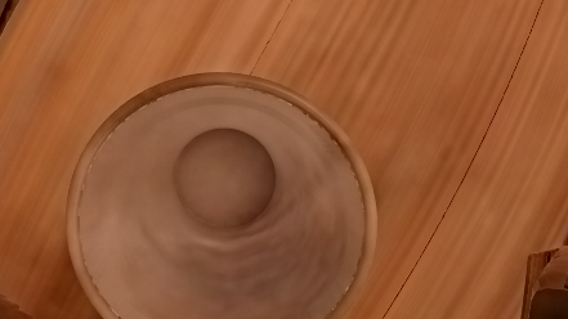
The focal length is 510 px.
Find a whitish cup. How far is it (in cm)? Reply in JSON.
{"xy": [175, 250], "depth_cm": 23.6}
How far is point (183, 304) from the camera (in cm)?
19.5
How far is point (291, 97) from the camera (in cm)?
16.5
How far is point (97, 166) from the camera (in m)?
0.172
